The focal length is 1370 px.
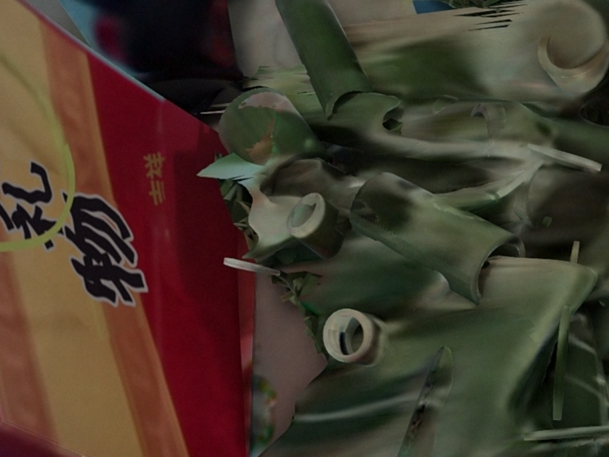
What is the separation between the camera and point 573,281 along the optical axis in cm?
48.2

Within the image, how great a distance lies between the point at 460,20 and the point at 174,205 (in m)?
0.152

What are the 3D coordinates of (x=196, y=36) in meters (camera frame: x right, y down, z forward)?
(-0.053, -0.094, 0.673)

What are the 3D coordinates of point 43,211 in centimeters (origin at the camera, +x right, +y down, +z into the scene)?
(-10.3, -0.7, 54.5)

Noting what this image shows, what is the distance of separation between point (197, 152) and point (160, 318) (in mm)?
96

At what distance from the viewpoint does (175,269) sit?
602 mm

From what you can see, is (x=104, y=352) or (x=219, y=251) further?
(x=219, y=251)

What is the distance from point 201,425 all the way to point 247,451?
27 mm

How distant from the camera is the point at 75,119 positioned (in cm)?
58.4

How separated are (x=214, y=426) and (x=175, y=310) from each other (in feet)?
0.173

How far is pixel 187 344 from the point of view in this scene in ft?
1.925

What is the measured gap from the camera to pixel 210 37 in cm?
67.2

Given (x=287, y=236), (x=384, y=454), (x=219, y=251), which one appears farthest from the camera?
(x=219, y=251)

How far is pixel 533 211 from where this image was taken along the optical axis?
52.0 cm

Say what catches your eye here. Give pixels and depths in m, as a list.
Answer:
- broad green tube (397, 205): 0.536 m

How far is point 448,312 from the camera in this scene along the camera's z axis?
523 mm

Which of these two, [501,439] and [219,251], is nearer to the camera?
[501,439]

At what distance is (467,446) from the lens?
19.41 inches
